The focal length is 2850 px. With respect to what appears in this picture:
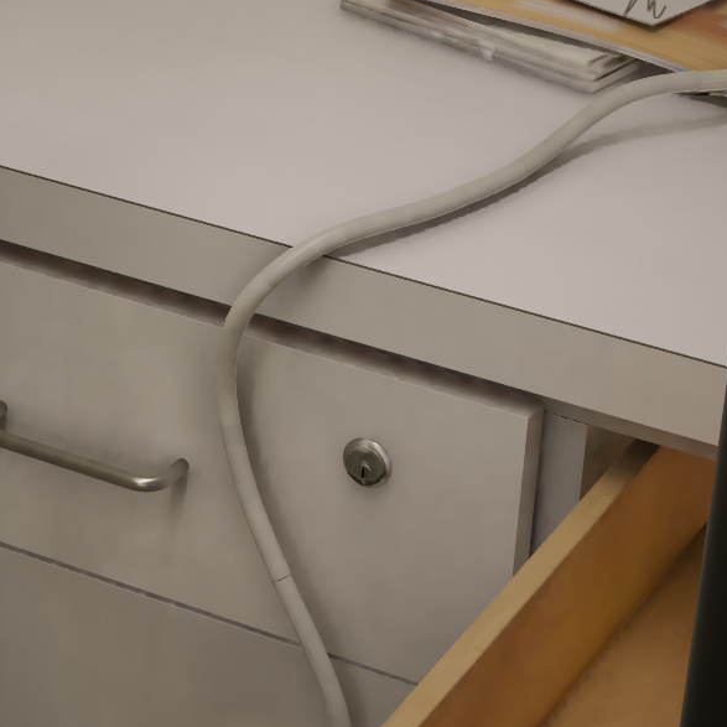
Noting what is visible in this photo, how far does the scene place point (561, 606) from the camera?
3.964ft

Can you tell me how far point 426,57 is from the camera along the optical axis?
147.1cm

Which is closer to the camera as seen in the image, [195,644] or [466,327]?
[466,327]

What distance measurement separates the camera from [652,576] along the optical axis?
132.5 cm

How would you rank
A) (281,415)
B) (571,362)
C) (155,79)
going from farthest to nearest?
(155,79)
(281,415)
(571,362)

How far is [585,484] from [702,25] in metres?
0.31

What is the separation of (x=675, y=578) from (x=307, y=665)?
0.18m

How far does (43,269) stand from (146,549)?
0.15 m

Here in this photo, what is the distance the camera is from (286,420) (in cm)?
131.0

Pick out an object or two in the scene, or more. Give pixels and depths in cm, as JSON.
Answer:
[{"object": "cord", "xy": [286, 588], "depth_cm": 130.8}, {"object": "magazines", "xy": [466, 47], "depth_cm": 147.6}]

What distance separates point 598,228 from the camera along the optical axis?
1.30m

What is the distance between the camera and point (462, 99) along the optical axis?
4.674 feet

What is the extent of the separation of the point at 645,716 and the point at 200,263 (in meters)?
0.29

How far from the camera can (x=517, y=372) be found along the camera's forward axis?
1.24 m

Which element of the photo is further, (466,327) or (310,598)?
(310,598)

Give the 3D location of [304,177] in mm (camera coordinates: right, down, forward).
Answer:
(-28, -87, 1332)

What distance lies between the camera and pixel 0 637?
1451mm

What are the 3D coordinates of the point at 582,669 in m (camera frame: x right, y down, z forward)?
(0.097, 0.135, 1.261)
